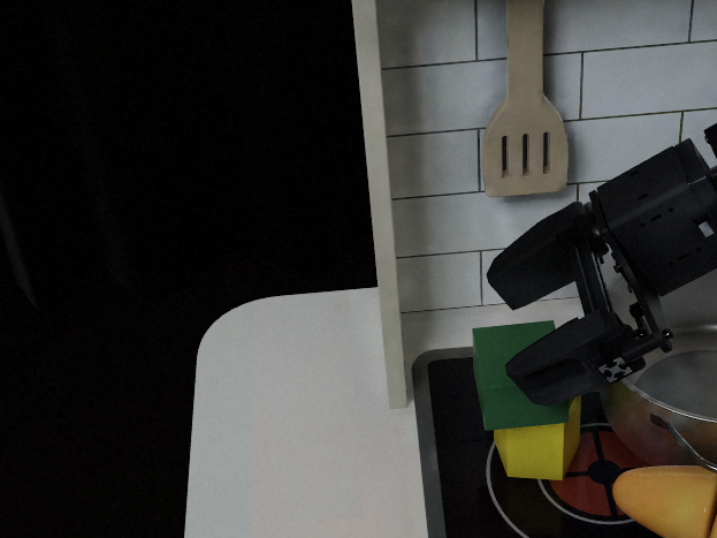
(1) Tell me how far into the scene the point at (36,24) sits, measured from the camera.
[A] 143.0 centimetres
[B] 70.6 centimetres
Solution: [A] 143.0 centimetres
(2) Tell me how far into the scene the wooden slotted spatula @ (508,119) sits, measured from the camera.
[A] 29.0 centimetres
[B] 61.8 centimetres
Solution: [B] 61.8 centimetres
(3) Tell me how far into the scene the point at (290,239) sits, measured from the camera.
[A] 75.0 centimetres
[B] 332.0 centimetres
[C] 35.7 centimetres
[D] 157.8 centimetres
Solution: [D] 157.8 centimetres
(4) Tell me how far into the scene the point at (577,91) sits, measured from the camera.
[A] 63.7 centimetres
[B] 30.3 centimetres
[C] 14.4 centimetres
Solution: [A] 63.7 centimetres
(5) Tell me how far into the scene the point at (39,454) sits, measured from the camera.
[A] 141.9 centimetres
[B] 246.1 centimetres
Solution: [A] 141.9 centimetres
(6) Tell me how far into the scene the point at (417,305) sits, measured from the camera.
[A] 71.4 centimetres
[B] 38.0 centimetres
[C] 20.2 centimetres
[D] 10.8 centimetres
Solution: [A] 71.4 centimetres
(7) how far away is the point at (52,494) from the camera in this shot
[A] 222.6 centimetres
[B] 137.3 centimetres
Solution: [B] 137.3 centimetres
